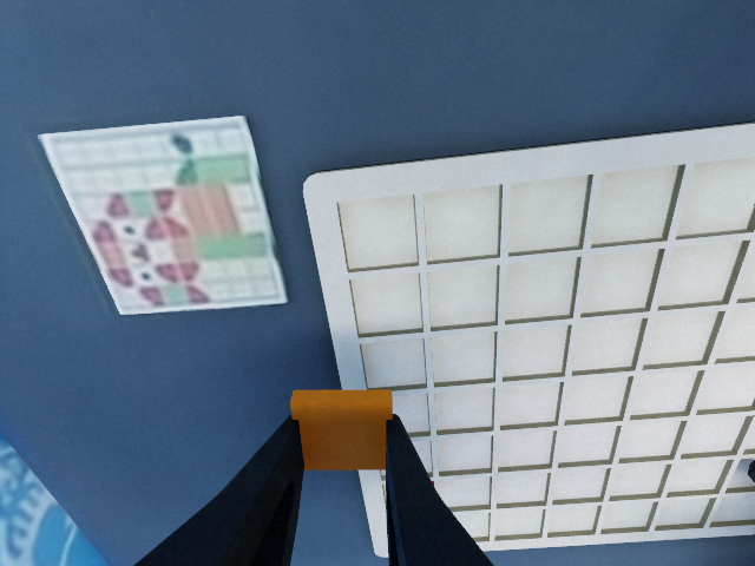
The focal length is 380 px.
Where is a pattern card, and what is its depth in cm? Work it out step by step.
Position in the image: (175, 192)
Opposite edges: (80, 227), (270, 209)
Size in the image = sqrt((270 - 80)^2 + (227 - 209)^2) = 191 px
Actual size ≈ 6.8 cm
Depth = focal length * actual size / size in the image = 380 * 6.8 / 191 = 13.5 cm
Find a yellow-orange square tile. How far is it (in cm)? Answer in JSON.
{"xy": [340, 425], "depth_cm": 9.5}
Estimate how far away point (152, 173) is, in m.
0.12
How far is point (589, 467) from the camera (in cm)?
18.4
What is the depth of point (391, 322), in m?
0.15
